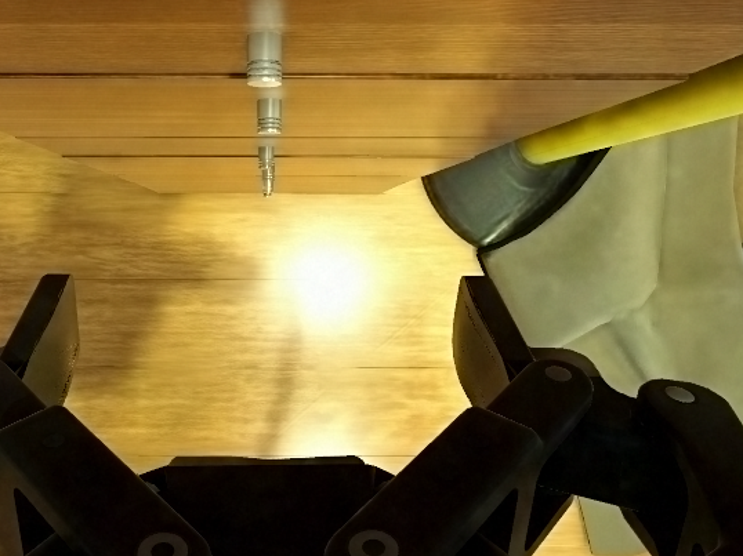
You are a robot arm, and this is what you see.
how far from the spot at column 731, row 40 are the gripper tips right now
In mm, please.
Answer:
192 millimeters
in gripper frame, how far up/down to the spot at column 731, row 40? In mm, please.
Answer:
37 millimeters up
